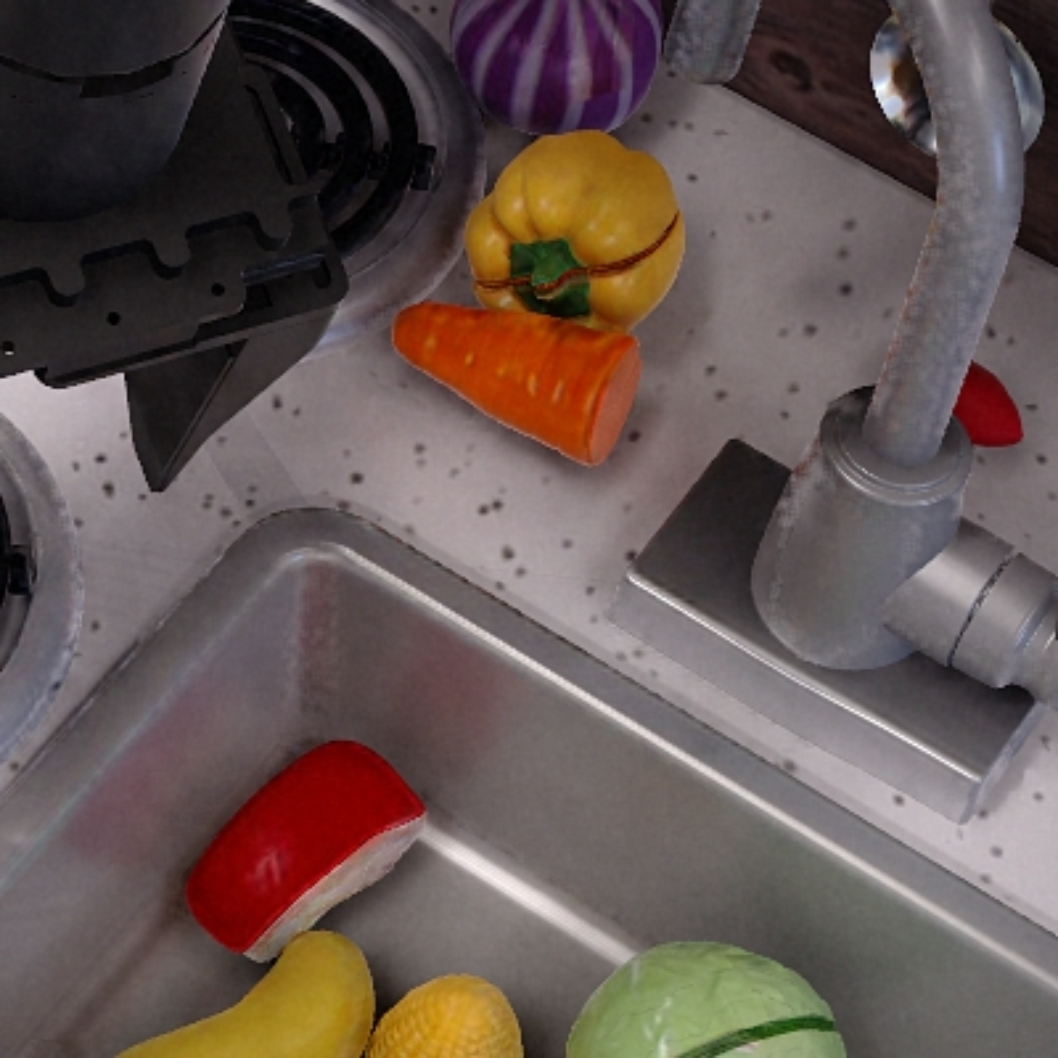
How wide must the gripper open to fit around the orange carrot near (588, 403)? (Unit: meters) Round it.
0.03m
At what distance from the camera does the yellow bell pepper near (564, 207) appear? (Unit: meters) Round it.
0.86m
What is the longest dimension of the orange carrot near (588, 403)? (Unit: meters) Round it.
0.06m
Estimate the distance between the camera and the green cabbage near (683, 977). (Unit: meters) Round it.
0.81m
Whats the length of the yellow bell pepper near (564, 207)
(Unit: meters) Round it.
0.05m
